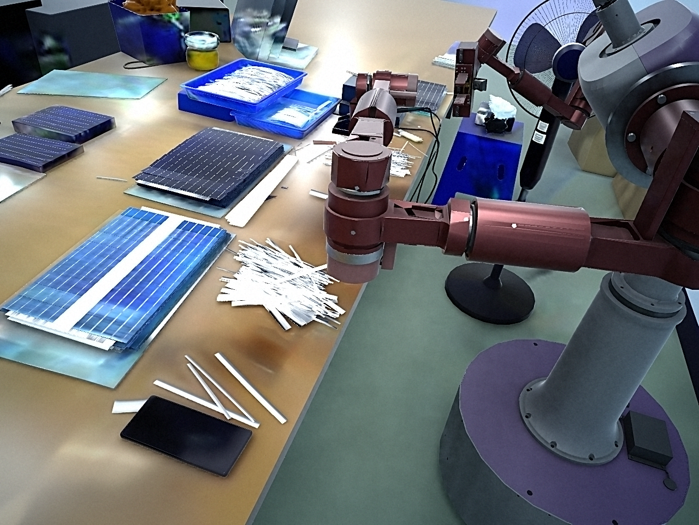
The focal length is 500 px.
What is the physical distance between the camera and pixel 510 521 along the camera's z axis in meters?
1.14

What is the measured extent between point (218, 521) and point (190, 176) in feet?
2.48

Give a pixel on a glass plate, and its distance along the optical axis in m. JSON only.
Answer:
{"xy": [21, 345], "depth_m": 0.722}

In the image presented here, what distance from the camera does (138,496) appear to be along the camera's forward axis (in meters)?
0.57

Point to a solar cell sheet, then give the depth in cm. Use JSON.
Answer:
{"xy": [203, 156], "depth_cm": 118.4}

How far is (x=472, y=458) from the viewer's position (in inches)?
46.91

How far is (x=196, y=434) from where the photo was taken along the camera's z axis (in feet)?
2.07

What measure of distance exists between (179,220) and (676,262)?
2.679 ft

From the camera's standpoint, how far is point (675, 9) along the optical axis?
2.449 ft

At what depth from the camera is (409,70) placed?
79.34 inches

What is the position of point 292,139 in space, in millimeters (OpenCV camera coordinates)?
(-158, -341, 1385)

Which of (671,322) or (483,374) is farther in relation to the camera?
(483,374)

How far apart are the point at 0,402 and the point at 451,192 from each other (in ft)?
6.62

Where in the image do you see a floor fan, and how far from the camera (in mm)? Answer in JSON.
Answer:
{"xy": [475, 280], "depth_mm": 2094}

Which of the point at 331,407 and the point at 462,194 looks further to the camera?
the point at 462,194

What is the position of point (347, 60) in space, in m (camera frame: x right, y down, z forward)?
(-0.008, -0.826, 2.046)

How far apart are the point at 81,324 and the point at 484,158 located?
6.214 feet

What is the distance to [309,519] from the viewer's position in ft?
4.26

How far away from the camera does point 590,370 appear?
1.07 meters

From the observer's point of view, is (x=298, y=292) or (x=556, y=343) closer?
(x=298, y=292)

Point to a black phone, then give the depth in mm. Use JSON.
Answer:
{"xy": [225, 443], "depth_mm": 624}
